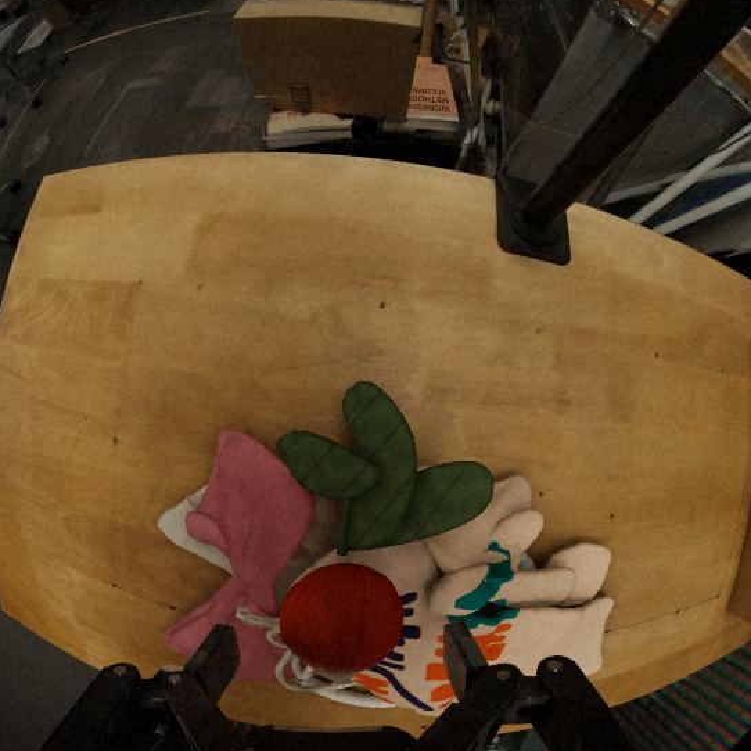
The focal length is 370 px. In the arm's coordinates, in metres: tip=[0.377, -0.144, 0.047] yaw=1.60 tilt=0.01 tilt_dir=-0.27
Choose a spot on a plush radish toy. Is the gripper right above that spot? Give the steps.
Plush radish toy: at (420, 509)
Going straight down, the gripper lands at: (342, 573)
Offset right in the picture ≈ 0.042 m
Offset up in the picture ≈ 0.044 m
Picture right, in the arm's axes = (cos(yaw), sin(yaw)) = (cos(1.60), sin(1.60)) = (-0.029, 1.000)
Picture up, in the arm's axes = (-sin(yaw), cos(yaw)) = (-1.000, -0.029)
Move = offset right × picture right + offset up × picture up = 0.042 × (-0.029, 1.000) + 0.044 × (-1.000, -0.029) = (-0.045, 0.041) m
New position = tip + move = (0.377, -0.144) + (-0.045, 0.041) = (0.332, -0.103) m
Length of the move = √((-0.045)² + 0.041²) = 0.061 m
Lined up (within 0.02 m)? 0.061 ≥ 0.02, so no
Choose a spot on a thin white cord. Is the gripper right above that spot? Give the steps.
Thin white cord: at (272, 639)
Going straight down, the gripper lands at: (342, 573)
Offset right in the picture ≈ -0.048 m
Offset up in the picture ≈ -0.063 m
Picture right, in the arm's axes = (cos(yaw), sin(yaw)) = (cos(1.60), sin(1.60)) = (-0.029, 1.000)
Picture up, in the arm's axes = (-sin(yaw), cos(yaw)) = (-1.000, -0.029)
Move = offset right × picture right + offset up × picture up = -0.048 × (-0.029, 1.000) + (-0.063) × (-1.000, -0.029) = (0.064, -0.046) m
New position = tip + move = (0.377, -0.144) + (0.064, -0.046) = (0.441, -0.190) m
Length of the move = √(0.064² + (-0.046)²) = 0.079 m
Lined up (within 0.02 m)? 0.079 ≥ 0.02, so no
